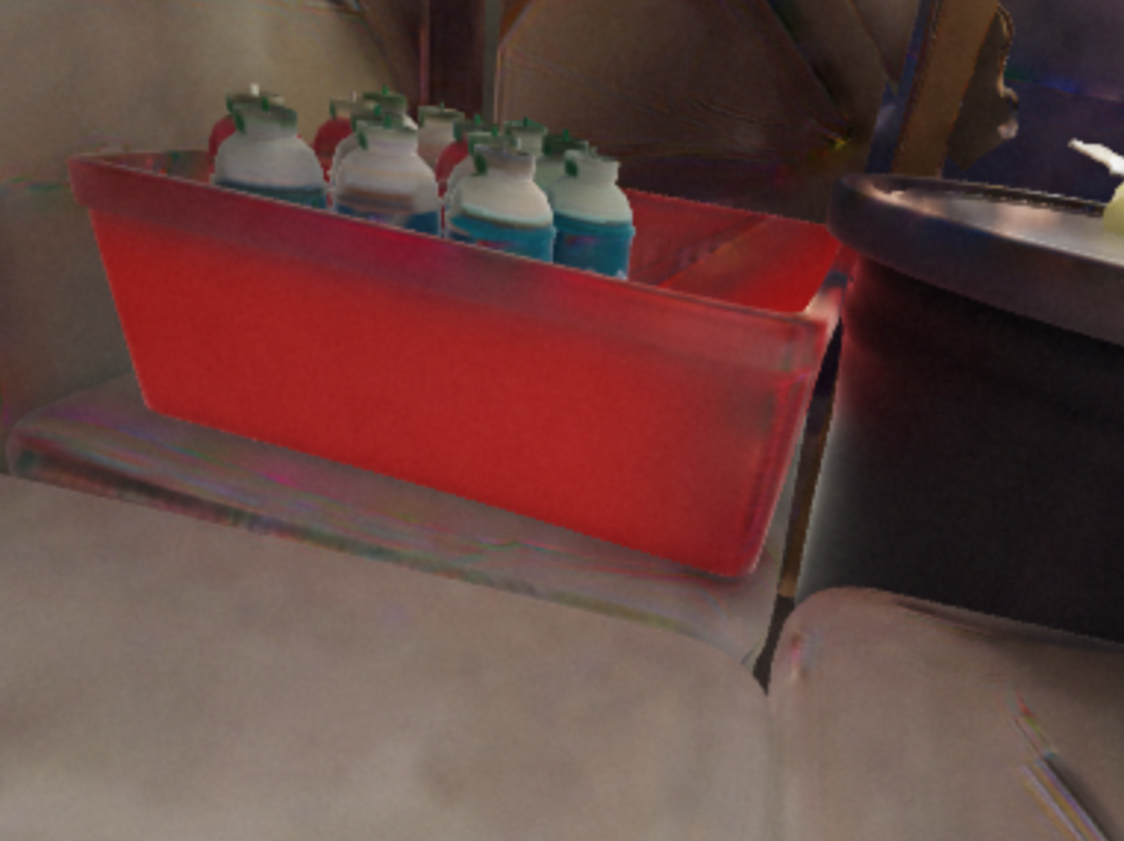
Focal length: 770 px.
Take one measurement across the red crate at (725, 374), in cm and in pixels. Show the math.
Real span ≈ 43.2 cm
Opposite edges: (74, 199), (805, 409)
Span in pixels = sqrt((805 - 74)^2 + (409 - 199)^2) = 761 px
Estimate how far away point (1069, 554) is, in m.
0.47
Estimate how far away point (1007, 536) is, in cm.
48.6
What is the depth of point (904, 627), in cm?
41.9
